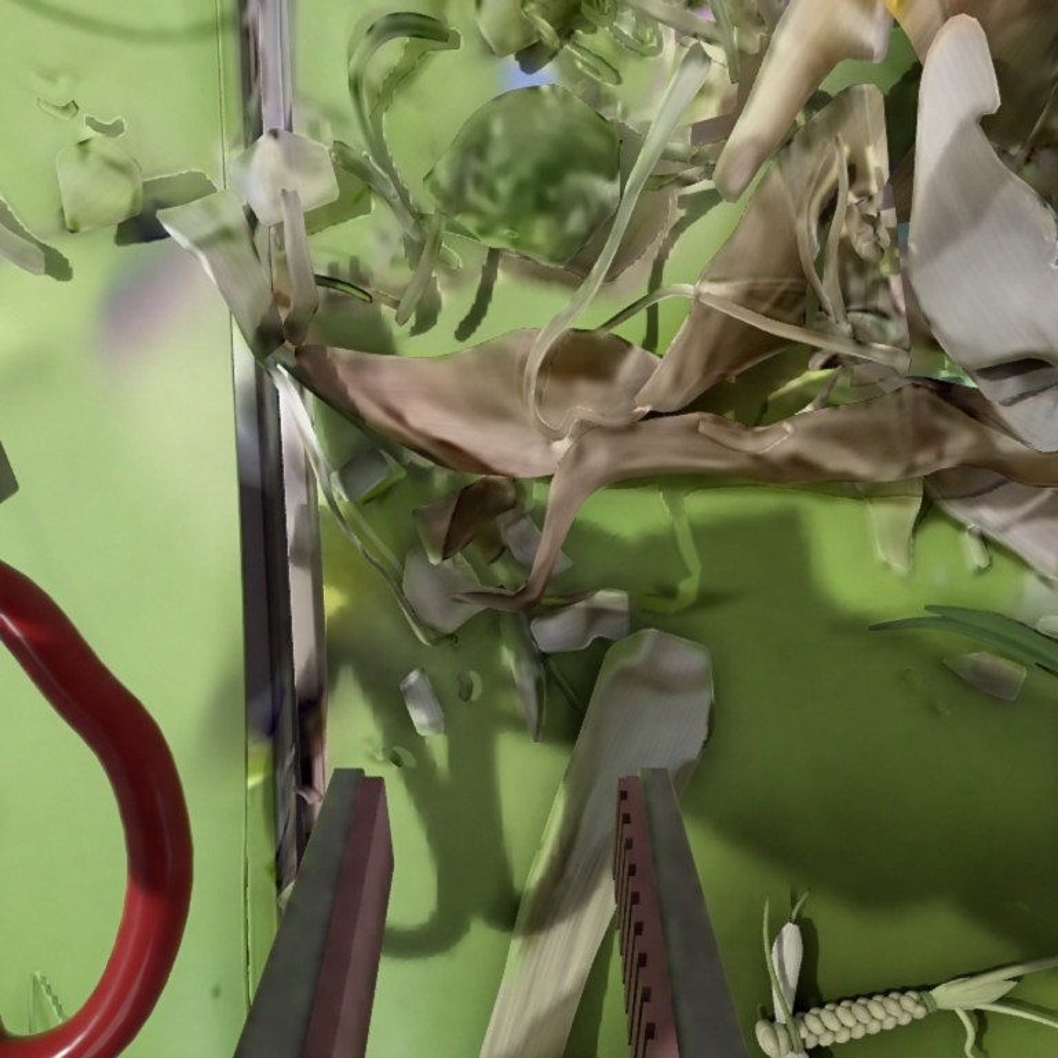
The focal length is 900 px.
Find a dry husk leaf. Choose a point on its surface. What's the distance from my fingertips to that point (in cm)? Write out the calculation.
Where the fingertips would meet: at (502, 824), depth ≈ 13.0 cm
Dry husk leaf: at (988, 316), depth ≈ 26.3 cm
Ahead = object depth - fingertip depth = 26.3 - 13.0 = 13.3 cm
Right of the fingertips ≈ 13.9 cm
Down from the fingertips ≈ -10.6 cm
Total distance = √(ahead² + right² + down²) = √(13.3² + 13.9² + (-10.6)²) = 22.0 cm
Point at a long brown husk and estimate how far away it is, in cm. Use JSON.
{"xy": [898, 451], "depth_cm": 24.6}
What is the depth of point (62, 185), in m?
0.282
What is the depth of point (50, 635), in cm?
17.2
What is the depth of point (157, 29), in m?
0.305
